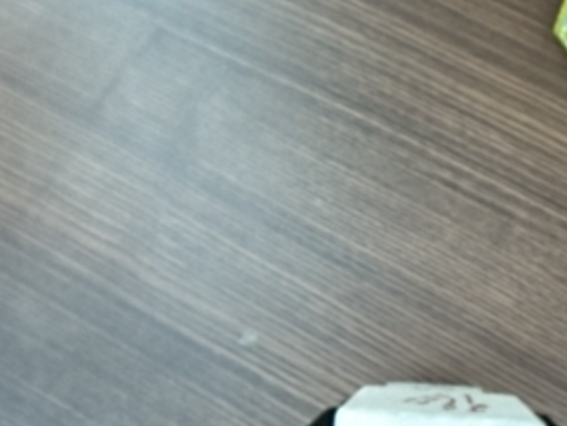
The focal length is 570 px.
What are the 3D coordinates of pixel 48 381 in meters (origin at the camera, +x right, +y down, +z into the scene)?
(-0.087, 0.067, 0.241)

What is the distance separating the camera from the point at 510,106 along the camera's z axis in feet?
0.706

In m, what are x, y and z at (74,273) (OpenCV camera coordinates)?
(-0.078, 0.026, 0.248)

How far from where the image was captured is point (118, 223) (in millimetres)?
248

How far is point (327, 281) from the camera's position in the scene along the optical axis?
220 millimetres

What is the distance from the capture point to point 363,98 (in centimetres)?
23.2

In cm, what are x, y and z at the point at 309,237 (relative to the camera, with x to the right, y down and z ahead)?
(1.2, 1.1, 22.5)

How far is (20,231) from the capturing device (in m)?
0.258

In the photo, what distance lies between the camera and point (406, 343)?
20.6cm

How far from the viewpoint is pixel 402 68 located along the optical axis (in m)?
0.230

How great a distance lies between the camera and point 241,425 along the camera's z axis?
0.216 m

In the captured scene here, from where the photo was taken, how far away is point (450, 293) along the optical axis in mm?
206
